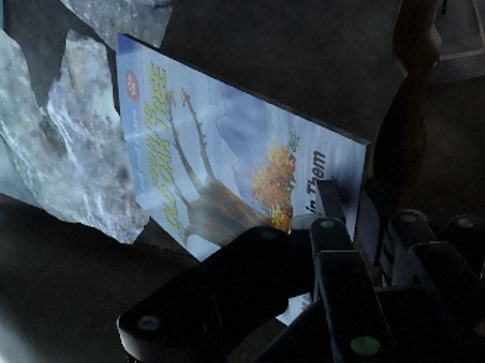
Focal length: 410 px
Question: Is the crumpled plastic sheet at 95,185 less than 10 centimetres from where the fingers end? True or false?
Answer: false

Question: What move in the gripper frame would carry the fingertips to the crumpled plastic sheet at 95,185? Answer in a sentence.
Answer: It's 19.0 centimetres to the left, 6.3 centimetres down and 16.6 centimetres forward in the gripper's frame.

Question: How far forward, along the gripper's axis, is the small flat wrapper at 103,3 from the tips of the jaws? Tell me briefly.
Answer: Still 14.0 centimetres.

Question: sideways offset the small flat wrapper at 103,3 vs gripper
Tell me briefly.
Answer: Around 15.7 centimetres to the left.

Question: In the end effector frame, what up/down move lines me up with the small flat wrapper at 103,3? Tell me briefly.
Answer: Should be 9.4 centimetres up.

